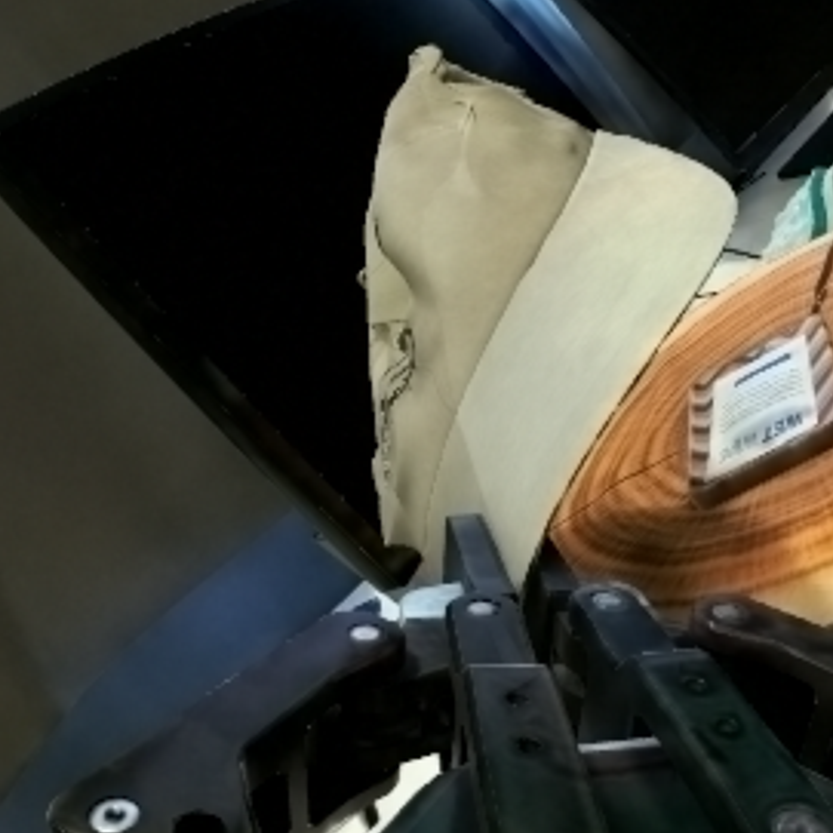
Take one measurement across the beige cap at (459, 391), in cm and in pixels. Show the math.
True span ~ 13.8 cm
Edges: (390, 547), (579, 126)
Span in pixels = sqrt((579 - 390)**2 + (547 - 126)**2) = 461 px
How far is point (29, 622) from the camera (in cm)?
64.5
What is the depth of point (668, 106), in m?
0.733
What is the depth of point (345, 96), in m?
0.546
